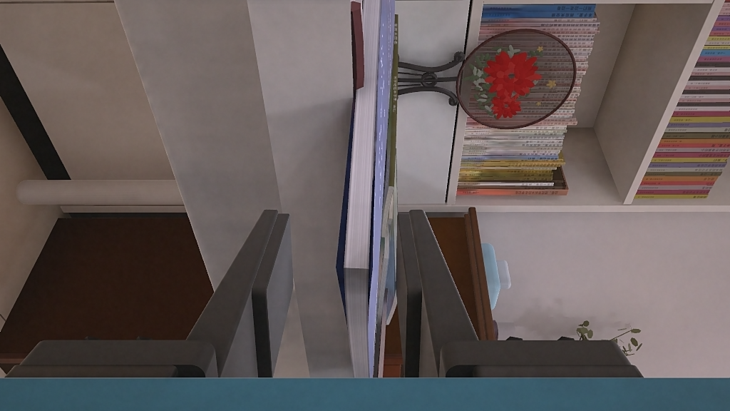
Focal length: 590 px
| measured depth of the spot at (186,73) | 24 cm |
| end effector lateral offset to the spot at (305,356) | left: 4 cm |
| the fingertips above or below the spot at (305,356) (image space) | above |
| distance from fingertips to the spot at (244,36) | 11 cm |
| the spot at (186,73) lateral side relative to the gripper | left |
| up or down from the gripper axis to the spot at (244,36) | up |
